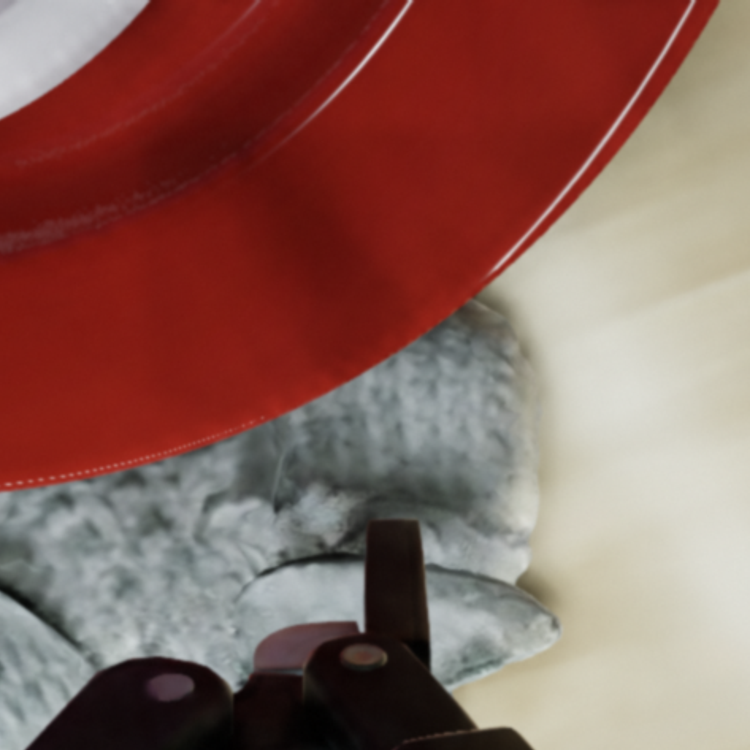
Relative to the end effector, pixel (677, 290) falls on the right.
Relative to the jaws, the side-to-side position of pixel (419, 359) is 0.9 inches left.
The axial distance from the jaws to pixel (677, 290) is 1.8 inches.
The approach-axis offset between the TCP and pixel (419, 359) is 1.7 inches.
